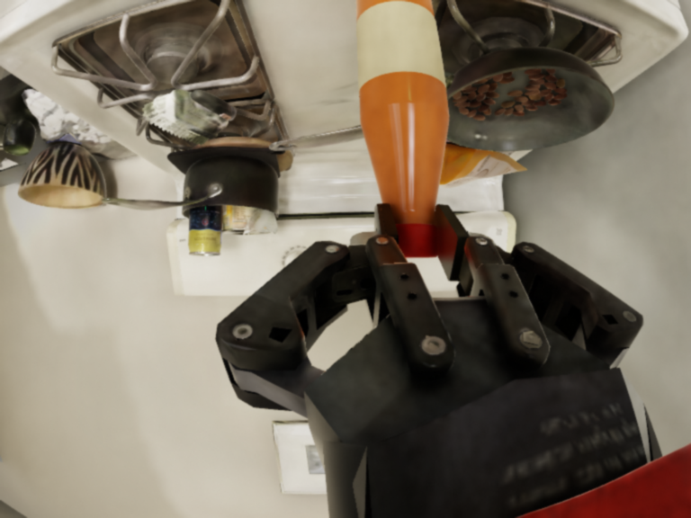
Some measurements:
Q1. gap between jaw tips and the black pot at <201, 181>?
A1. approx. 15.9 inches

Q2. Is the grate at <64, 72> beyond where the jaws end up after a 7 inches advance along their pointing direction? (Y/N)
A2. N

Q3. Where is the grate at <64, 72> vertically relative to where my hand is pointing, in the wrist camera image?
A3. 4.6 inches up

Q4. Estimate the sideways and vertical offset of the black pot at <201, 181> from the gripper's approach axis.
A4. 9.8 inches to the left, 2.9 inches down

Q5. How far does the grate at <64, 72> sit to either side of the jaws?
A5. 12.6 inches to the left

